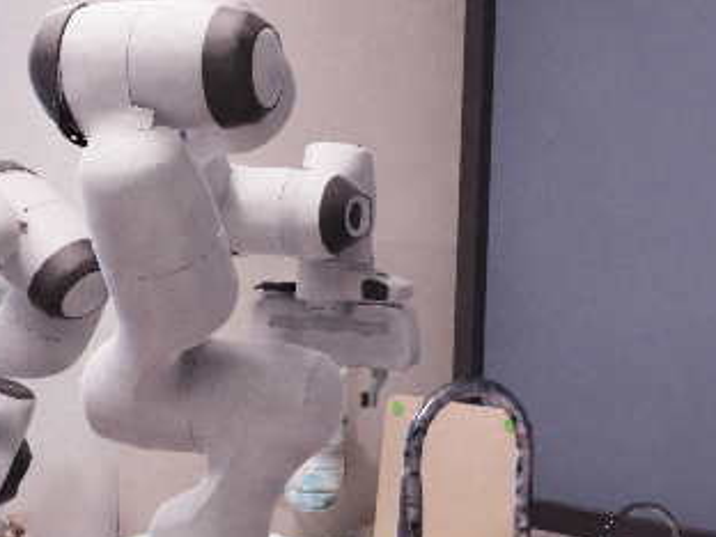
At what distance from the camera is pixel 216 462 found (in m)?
1.46

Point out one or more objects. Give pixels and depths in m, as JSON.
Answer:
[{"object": "dark tap", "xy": [407, 526], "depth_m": 2.011}]

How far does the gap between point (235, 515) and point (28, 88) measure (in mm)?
1096

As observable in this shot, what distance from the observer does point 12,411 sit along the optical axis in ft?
6.92

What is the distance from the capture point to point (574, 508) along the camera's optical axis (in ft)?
8.12

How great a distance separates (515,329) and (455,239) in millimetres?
184

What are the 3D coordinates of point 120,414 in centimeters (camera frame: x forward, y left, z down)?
(148.3, 21.7, 13.4)

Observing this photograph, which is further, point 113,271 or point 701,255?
point 701,255

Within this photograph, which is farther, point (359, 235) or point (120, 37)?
point (359, 235)

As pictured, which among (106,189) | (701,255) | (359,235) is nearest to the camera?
(106,189)

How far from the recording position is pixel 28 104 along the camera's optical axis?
2373 millimetres

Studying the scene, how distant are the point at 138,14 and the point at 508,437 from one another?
1.09 m

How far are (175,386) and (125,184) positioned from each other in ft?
0.78

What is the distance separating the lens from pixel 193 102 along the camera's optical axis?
52.00 inches

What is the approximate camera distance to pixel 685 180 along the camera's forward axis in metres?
2.35

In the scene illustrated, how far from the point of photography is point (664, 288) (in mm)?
2374

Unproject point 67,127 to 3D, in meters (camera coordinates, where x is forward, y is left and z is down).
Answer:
(1.369, 0.244, -0.119)

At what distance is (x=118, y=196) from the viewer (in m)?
1.31
